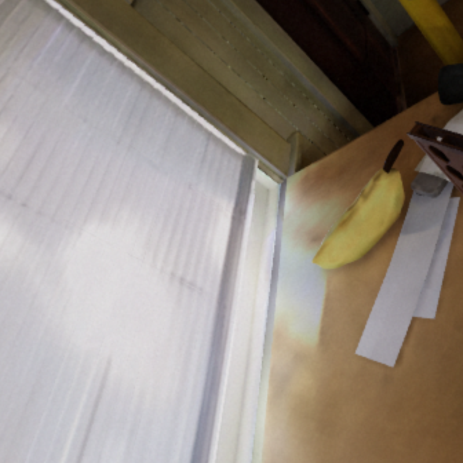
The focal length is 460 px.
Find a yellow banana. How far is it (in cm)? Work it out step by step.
Location: (374, 219)
Opposite edges: (355, 199), (390, 227)
Size in the image = sqrt((390 - 355)^2 + (227 - 199)^2) = 45 px
True size: about 7.0 cm
Distance from the camera = focal length * true size / size in the image = 460 * 7.0 / 45 = 71.6 cm
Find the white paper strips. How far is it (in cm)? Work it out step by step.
Location: (382, 341)
Opposite edges: (374, 360), (433, 198)
Size in the image = sqrt((433 - 374)^2 + (360 - 198)^2) = 172 px
True size: about 26.1 cm
Distance from the camera = focal length * true size / size in the image = 460 * 26.1 / 172 = 69.8 cm
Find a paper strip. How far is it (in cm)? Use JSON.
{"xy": [430, 294], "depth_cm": 64.1}
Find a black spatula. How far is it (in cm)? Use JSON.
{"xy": [452, 77], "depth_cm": 75.8}
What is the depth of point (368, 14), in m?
2.209
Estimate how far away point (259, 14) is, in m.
1.329
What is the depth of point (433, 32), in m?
1.077
